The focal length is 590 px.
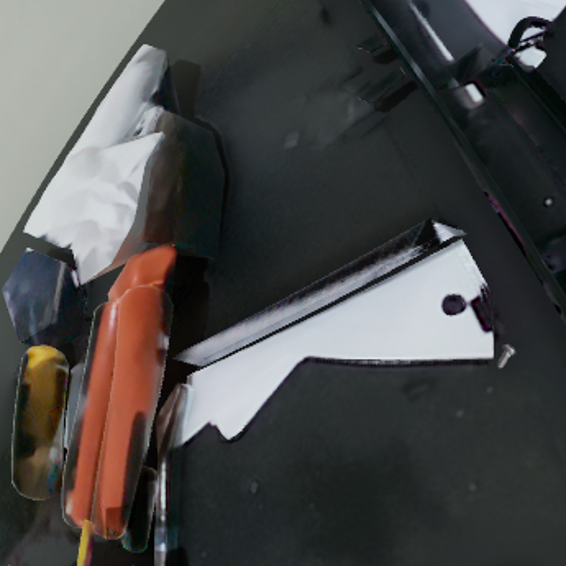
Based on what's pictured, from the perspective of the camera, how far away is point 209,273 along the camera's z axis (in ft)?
0.914

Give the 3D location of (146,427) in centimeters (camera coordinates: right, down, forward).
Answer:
(-5.5, 6.0, 23.1)

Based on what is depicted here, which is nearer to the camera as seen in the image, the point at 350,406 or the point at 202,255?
the point at 350,406

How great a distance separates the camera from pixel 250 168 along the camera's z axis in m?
0.282

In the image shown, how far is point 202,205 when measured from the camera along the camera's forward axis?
0.273 m

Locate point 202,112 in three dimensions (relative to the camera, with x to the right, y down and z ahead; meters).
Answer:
(-0.048, -0.099, 0.331)

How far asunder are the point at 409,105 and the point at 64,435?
25.7cm

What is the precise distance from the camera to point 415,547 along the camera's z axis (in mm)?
168

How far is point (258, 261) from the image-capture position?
0.257 m

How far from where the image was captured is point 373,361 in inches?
7.92

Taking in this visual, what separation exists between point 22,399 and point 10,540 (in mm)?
115

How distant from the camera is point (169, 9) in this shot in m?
0.422

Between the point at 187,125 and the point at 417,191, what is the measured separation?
0.135 m

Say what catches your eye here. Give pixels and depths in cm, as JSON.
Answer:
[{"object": "yellow black tool handle", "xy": [30, 465], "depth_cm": 29.0}, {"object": "dark blue angular slab", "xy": [45, 287], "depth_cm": 35.2}]

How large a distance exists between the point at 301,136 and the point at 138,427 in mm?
147

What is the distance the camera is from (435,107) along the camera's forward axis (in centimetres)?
18.4

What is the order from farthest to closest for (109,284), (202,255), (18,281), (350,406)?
(18,281)
(109,284)
(202,255)
(350,406)

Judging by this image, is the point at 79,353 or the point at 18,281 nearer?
the point at 79,353
